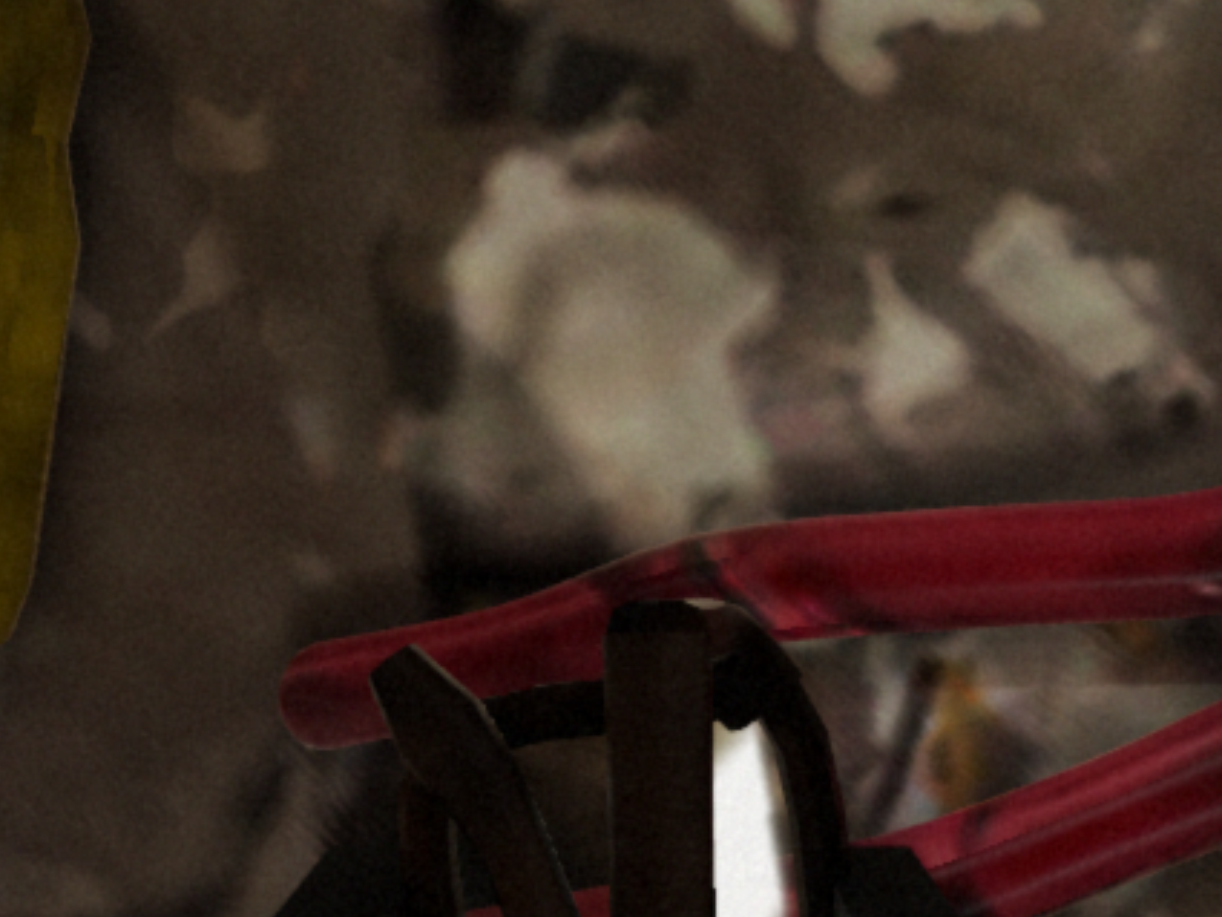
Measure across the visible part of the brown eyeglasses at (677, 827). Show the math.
Actual size ≈ 3.4 cm
Edges: (399, 859), (844, 809)
Size in the image = sqrt((844 - 399)^2 + (859 - 809)^2) = 448 px
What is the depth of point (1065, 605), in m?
0.150
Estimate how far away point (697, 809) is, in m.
0.083
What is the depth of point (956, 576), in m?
0.152
